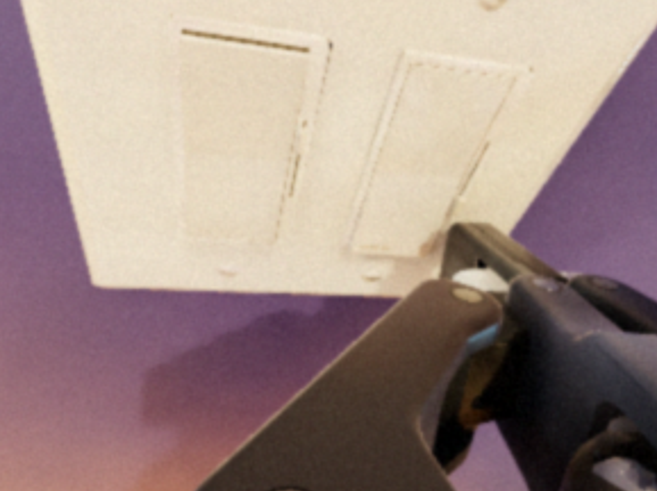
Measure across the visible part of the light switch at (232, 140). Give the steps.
Real size ≈ 2.4 cm
Edge pixels: (184, 134), (290, 149)
Apparent size = √((290 - 184)² + (149 - 134)²) = 107 px
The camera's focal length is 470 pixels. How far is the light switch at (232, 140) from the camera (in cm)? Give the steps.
Distance from the camera = focal length · real size / apparent size = 470 · 2.4 / 107 = 10.5 cm
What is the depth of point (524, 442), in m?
0.075
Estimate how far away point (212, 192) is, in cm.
11.9
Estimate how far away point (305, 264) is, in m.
0.148
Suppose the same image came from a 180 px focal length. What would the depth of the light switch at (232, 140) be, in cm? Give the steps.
Distance from the camera = focal length · real size / apparent size = 180 · 2.4 / 107 = 4.0 cm
